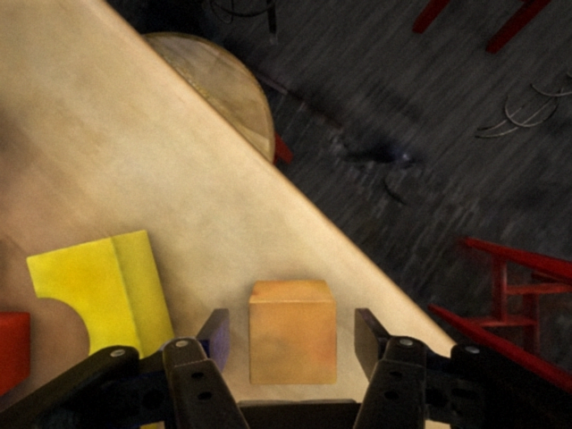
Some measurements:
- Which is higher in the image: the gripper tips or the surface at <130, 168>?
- The surface at <130, 168>
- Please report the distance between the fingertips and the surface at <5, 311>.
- Approximately 155 millimetres
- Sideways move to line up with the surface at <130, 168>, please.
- 85 millimetres left
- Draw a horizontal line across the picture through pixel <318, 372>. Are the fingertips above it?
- Yes
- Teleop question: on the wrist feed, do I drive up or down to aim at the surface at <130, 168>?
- Up
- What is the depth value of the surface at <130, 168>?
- Approximately 166 millimetres
